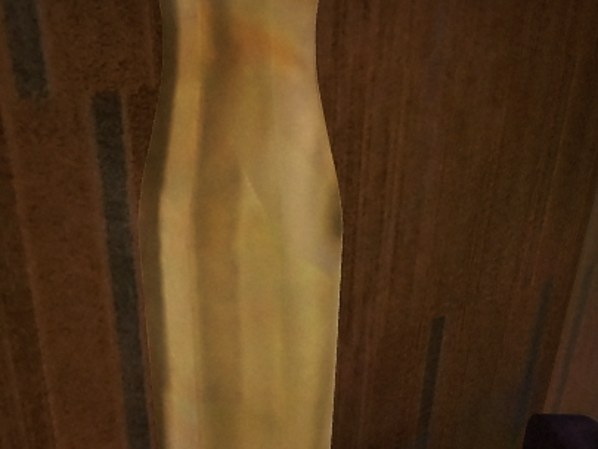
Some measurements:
Operator: Hey, which is nearer the camera, the foosball rod handle at (236, 374) or the point at (434, 346)?
A) the point at (434, 346) B) the foosball rod handle at (236, 374)
Robot: B
Operator: What's the z-distance of the point at (517, 50) from the camera?
A) 2.33 m B) 1.36 m
Robot: B
Operator: Guess how far the point at (346, 405) is from the lens.
A) 2.52 m B) 1.42 m
Robot: B
Operator: Depth-wise, which is further back, the point at (39, 33) or the point at (448, 356)?
A) the point at (39, 33) B) the point at (448, 356)
Robot: B
Operator: Camera distance of the point at (421, 161)?
A) 0.90 m B) 1.30 m C) 0.62 m
Robot: B
Operator: Give me the range from the camera to the point at (567, 238).
A) 0.88 m B) 1.71 m C) 0.23 m D) 0.45 m
Robot: B
